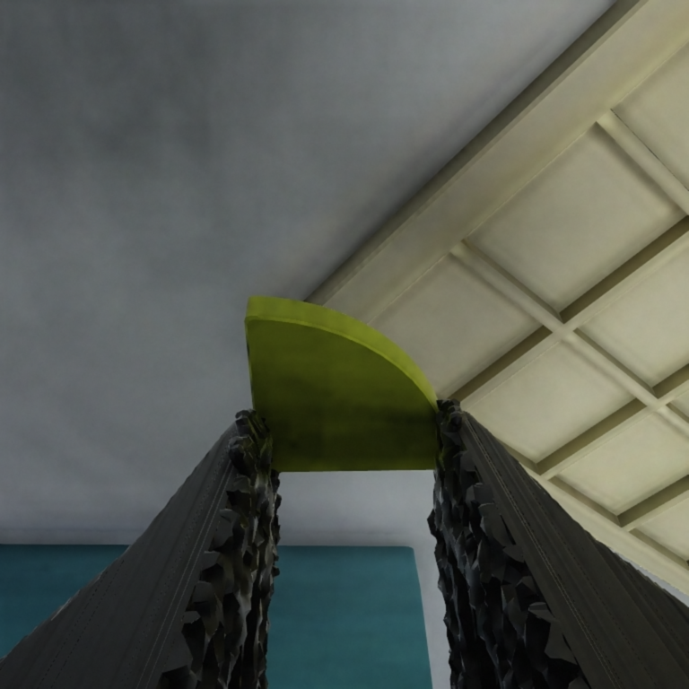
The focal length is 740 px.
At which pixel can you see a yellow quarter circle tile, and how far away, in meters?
(315, 407), 0.093 meters

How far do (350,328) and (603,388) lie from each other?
0.080 metres

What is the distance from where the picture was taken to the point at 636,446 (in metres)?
0.160

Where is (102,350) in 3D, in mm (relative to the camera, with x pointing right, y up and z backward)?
(-46, -1, -141)

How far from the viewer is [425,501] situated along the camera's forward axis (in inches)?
6.82

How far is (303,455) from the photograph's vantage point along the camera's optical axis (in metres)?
0.098

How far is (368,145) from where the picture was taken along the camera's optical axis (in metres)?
0.117

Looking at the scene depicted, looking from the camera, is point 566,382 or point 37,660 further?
point 566,382

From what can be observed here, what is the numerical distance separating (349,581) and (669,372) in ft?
0.283

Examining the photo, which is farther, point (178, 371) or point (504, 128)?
point (178, 371)

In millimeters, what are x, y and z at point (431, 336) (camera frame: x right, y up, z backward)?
(16, 1, -139)

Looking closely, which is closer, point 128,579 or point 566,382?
point 128,579

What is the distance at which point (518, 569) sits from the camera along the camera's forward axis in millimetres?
63

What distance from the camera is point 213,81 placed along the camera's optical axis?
10.9 centimetres

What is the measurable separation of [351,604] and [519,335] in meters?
0.076

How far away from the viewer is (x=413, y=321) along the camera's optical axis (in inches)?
5.36

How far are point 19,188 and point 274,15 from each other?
0.050m

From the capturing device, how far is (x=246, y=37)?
0.346 ft
